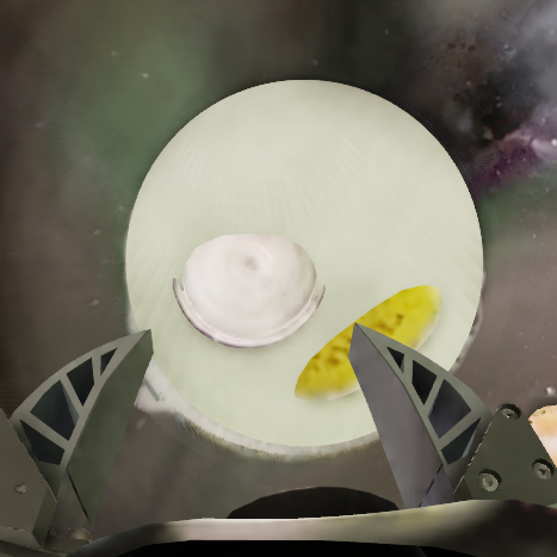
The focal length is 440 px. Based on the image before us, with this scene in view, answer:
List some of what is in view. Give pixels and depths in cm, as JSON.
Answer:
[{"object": "round white disc", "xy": [220, 274], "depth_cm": 27.5}]

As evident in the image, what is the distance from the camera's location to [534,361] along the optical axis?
0.887ft

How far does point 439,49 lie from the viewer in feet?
0.833

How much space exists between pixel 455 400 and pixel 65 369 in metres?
0.113

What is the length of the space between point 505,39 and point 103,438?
12.01 inches

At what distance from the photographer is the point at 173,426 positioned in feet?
0.889

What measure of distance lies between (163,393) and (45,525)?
21.4 centimetres

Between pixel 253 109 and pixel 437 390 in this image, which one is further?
pixel 253 109

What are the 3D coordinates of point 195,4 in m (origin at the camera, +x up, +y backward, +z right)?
(0.166, -0.225, -0.046)

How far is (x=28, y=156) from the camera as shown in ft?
0.693

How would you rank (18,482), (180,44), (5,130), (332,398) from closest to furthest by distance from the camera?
1. (18,482)
2. (5,130)
3. (180,44)
4. (332,398)

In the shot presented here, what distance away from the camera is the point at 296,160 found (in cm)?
28.3

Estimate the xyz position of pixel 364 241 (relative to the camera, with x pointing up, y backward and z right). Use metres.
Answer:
(0.025, -0.291, 0.058)

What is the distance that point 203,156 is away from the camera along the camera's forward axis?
277 mm

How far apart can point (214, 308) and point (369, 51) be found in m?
0.201

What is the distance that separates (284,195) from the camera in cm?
28.4

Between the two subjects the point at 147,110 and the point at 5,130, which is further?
the point at 147,110

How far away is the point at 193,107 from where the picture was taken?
27.1 centimetres
